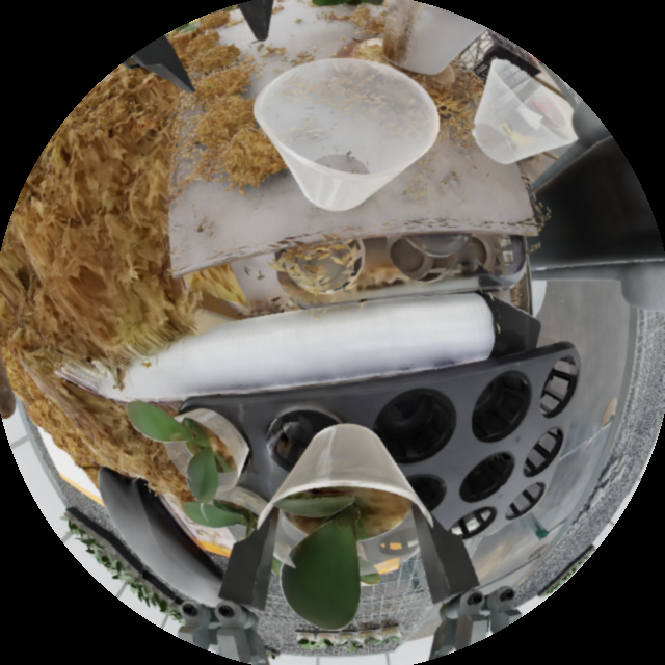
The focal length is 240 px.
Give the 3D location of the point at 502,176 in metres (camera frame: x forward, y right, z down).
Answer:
(0.131, 0.143, -0.132)

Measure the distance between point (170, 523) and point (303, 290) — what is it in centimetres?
50.7

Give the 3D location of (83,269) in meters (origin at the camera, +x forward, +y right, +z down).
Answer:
(0.107, -0.198, -0.050)

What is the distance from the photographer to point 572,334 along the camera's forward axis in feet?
2.771

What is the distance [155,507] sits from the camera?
0.862 ft

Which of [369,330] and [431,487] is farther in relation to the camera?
[431,487]

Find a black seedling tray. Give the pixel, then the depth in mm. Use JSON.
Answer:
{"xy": [474, 414], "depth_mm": 220}

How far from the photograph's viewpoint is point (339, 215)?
0.139m

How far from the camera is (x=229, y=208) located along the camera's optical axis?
5.44 inches

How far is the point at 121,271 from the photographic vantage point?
136mm

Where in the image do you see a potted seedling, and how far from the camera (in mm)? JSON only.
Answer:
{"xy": [321, 556], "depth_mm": 77}

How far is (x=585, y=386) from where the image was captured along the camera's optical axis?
0.887m

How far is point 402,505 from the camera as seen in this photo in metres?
0.092

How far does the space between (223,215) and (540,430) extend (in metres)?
0.361

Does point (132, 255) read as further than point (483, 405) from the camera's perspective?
No

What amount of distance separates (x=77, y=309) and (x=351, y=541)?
26.4 centimetres

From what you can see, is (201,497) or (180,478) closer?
(201,497)

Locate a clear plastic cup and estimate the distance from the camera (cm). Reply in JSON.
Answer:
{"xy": [333, 108], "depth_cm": 9.2}

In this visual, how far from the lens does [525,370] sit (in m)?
0.163

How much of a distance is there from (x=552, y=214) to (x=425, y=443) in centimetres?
39.2
